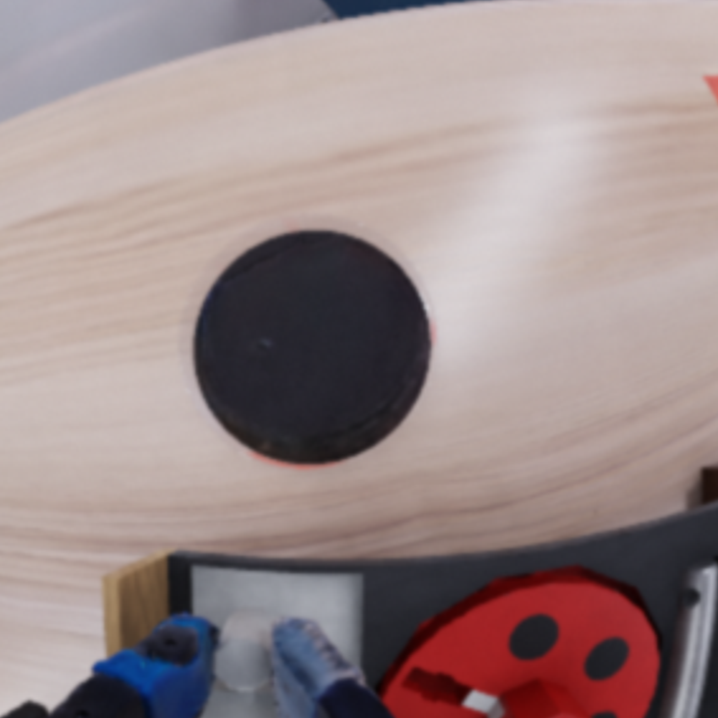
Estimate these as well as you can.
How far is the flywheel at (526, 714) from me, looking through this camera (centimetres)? 9 centimetres.
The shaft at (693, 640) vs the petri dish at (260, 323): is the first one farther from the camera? No.
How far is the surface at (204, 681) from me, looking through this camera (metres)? Estimated at 0.08 metres.
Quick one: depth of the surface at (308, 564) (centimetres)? Roughly 11 centimetres from the viewpoint.
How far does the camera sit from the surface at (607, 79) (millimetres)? Looks like 185 millimetres.
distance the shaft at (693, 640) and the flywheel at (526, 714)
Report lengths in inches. The distance is about 2 inches.
